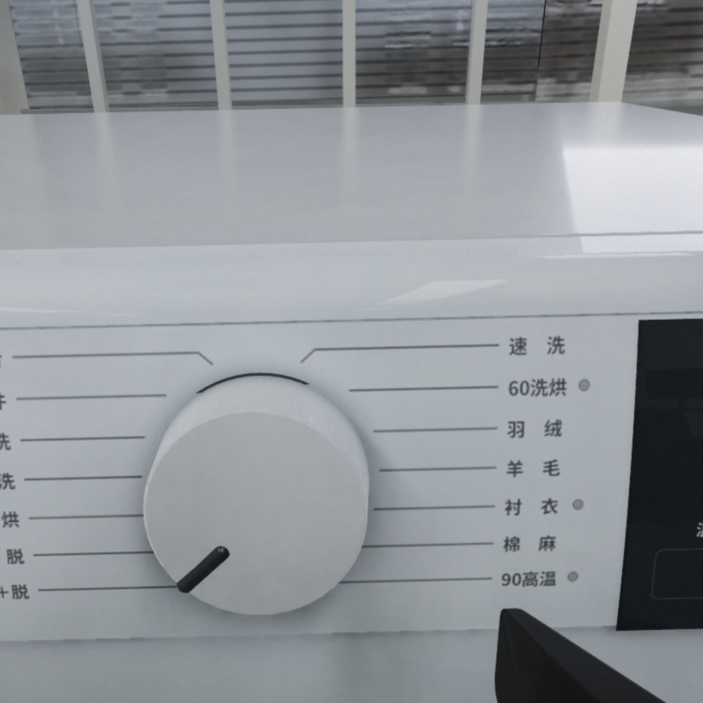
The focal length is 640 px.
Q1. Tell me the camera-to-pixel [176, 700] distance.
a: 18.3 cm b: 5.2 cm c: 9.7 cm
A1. a

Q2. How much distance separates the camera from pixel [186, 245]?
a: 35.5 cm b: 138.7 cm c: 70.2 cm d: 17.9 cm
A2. d

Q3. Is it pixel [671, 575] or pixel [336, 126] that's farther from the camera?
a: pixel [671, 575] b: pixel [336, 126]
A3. b

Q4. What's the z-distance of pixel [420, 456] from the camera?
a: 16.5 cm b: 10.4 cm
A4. a

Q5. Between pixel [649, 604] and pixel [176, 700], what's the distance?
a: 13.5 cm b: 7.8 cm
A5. a

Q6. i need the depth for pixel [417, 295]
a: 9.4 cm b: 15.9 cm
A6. b

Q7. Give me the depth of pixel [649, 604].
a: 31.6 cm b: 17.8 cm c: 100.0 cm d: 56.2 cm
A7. b

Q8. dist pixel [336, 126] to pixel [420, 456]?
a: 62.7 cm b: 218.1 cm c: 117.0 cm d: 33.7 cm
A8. d

